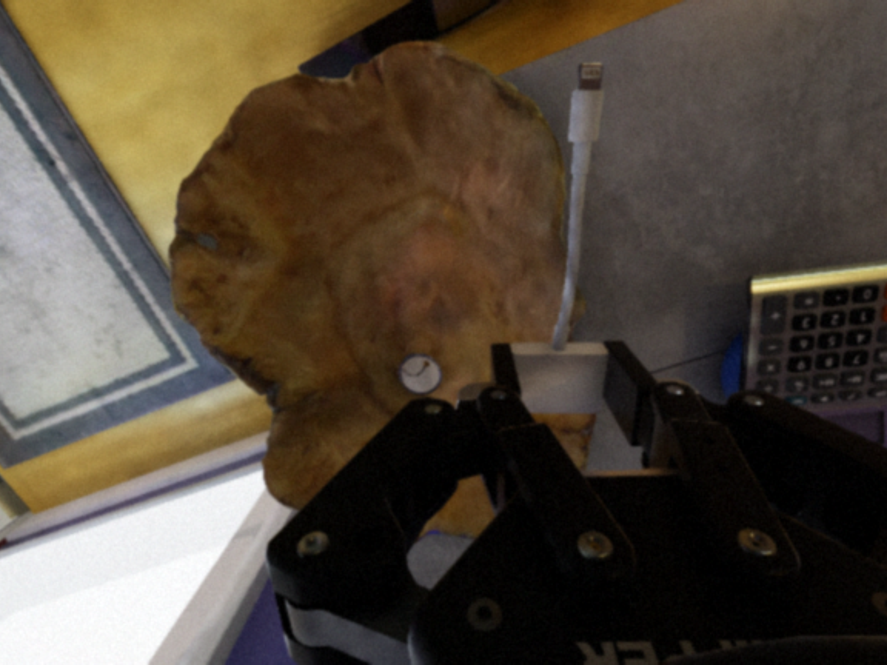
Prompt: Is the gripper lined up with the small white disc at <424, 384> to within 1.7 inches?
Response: No

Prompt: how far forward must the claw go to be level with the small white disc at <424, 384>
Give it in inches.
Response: 5.0

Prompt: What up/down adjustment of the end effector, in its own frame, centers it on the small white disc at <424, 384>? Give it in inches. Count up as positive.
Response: -3.0

